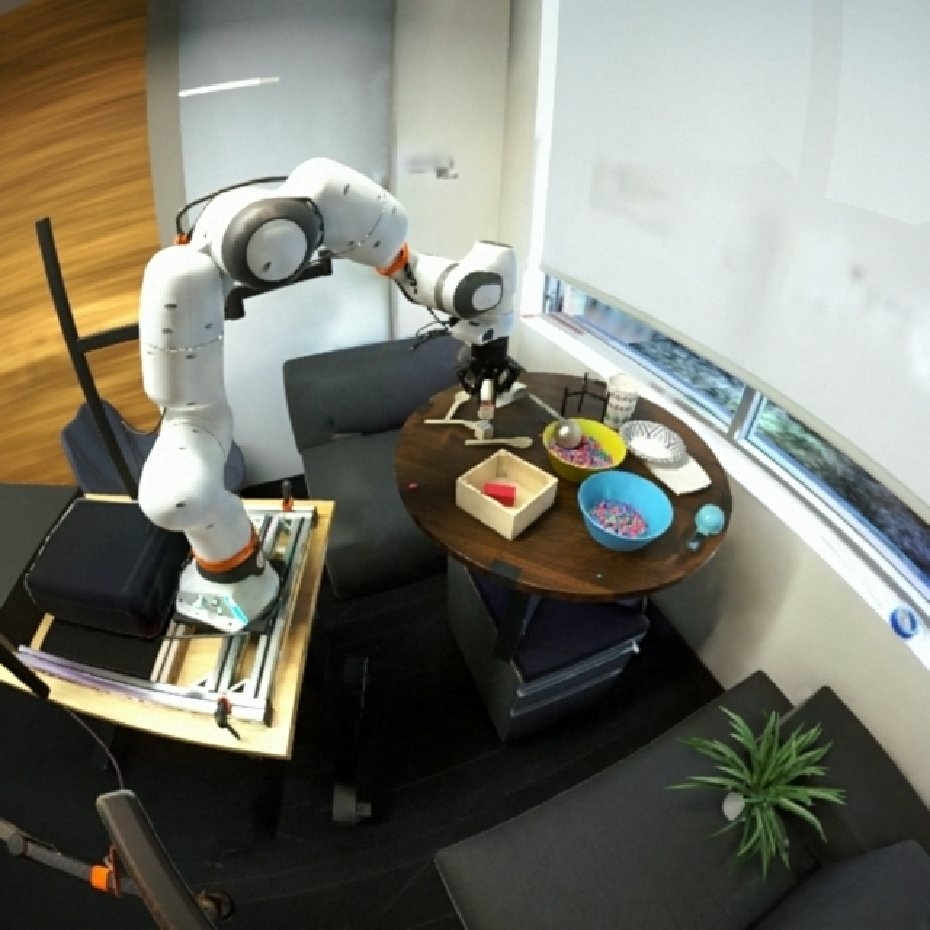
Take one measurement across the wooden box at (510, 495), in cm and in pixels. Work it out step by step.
True size ≈ 15.1 cm
Opposite edges: (471, 469), (540, 514)
Apparent size = √((540 − 471)² + (514 − 469)²) = 82 px
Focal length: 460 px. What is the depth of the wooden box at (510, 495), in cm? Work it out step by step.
Distance = focal length × true size ÷ apparent size = 460 × 15.1 ÷ 82 = 84.7 cm
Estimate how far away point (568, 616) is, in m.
1.145
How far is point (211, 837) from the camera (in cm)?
101.5
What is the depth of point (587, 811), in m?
0.930
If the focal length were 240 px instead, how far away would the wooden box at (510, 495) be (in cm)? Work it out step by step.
Distance = focal length × true size ÷ apparent size = 240 × 15.1 ÷ 82 = 44.2 cm
